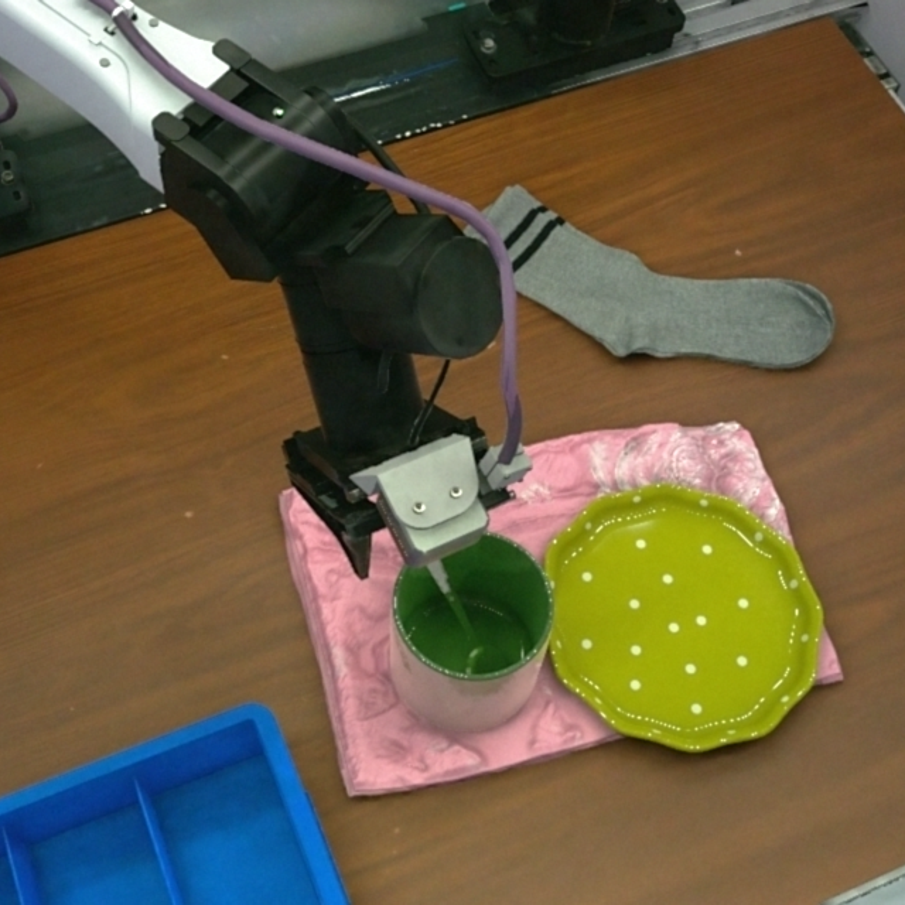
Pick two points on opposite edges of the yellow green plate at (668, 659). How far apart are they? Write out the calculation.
True size ≈ 19.8 cm
Edges: (677, 485), (692, 752)
Size in pixels = √((692 - 677)² + (752 - 485)²) = 267 px
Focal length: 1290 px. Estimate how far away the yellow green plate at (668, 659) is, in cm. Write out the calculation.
Distance = focal length · true size / size in pixels = 1290 · 19.8 / 267 = 95.7 cm
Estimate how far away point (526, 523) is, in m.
0.951
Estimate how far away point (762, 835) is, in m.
0.854
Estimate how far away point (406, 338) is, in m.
0.592
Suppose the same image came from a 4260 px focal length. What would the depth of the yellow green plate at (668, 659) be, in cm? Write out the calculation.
Distance = focal length · true size / size in pixels = 4260 · 19.8 / 267 = 315.9 cm
